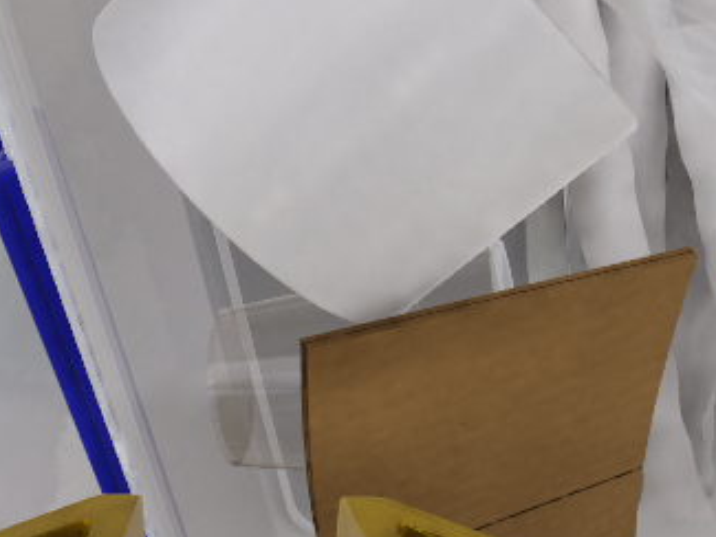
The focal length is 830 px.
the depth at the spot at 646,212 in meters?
0.16m
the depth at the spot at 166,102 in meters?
0.10m
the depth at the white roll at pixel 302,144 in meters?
0.09m
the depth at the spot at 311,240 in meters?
0.10m
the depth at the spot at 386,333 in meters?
0.11m
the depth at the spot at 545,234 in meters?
0.17m
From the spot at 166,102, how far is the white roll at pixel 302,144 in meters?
0.02m
